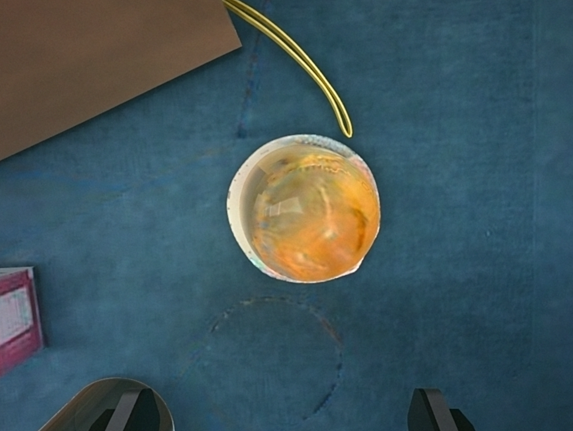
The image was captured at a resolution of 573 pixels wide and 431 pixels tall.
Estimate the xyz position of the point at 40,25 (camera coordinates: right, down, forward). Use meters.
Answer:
(-0.086, -0.066, 0.117)

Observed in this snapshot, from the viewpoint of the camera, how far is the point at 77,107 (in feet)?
0.623

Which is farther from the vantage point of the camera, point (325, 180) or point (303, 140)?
point (303, 140)

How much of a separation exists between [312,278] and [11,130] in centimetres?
18.1

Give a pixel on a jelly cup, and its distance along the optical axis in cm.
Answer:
(305, 235), 15.0 cm

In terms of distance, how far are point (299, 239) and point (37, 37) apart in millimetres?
126

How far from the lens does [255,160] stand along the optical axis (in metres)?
0.200

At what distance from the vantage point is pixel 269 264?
15.9 centimetres

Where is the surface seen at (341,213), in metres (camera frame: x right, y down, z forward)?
(0.026, -0.001, 0.151)

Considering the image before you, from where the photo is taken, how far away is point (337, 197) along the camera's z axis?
15.0cm

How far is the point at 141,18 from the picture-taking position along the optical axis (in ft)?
0.447

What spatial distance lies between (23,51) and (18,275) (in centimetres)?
15.6

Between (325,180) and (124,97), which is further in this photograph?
(124,97)

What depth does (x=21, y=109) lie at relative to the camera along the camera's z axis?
166 millimetres

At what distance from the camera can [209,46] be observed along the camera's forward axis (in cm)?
18.5

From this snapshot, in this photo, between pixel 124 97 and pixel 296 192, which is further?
pixel 124 97

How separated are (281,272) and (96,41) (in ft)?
0.418

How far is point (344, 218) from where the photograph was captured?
0.152 metres
